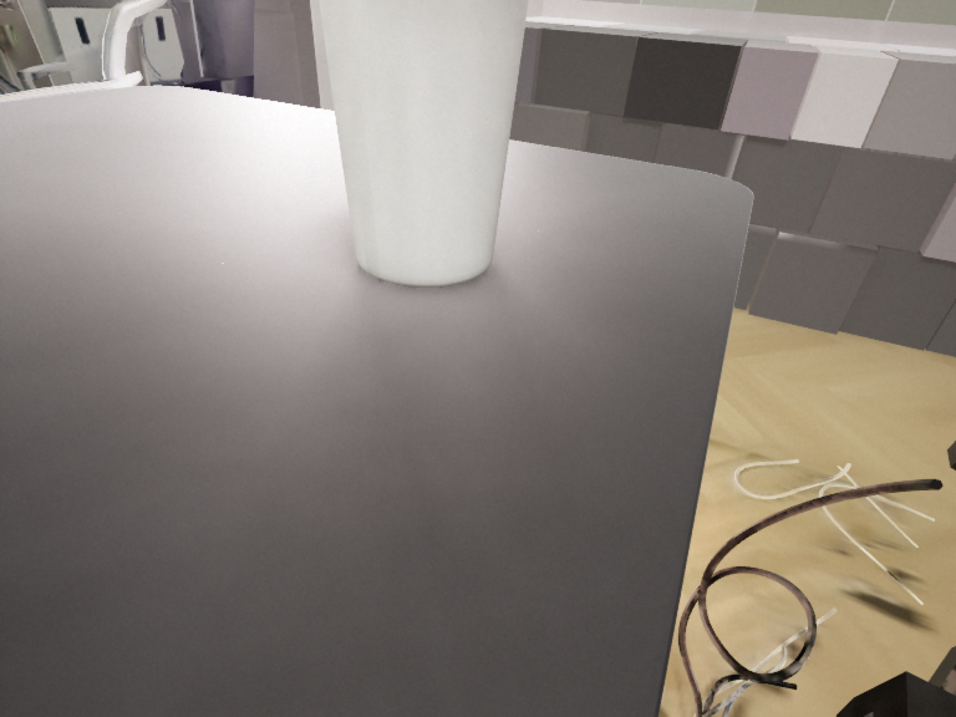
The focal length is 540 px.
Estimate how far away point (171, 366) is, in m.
0.193
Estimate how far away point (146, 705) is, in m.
0.104
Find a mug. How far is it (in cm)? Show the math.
Pixel: (425, 220)
Edge pixels: (338, 143), (509, 143)
Span in the image = 509 - 338 = 171 px
Actual span: about 7.2 cm
Depth = focal length * actual span / span in the image = 540 * 7.2 / 171 = 22.7 cm
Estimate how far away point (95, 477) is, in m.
0.149
